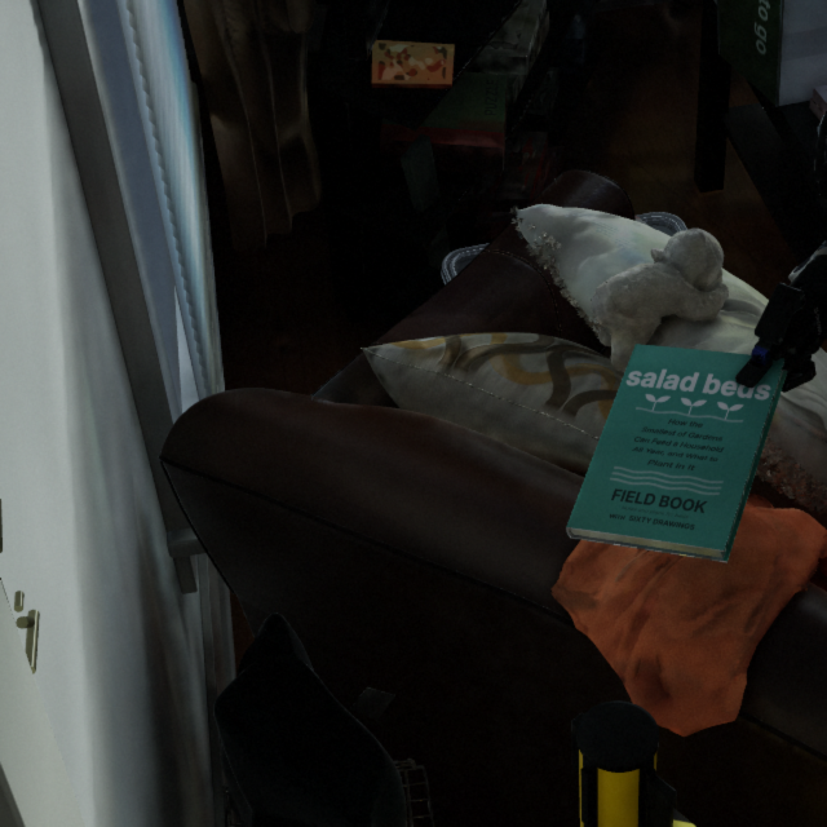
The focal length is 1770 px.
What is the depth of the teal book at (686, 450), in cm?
181.5
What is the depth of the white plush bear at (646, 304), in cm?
207.5
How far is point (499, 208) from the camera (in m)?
3.509
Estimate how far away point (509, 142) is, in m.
3.644
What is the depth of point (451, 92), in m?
3.389
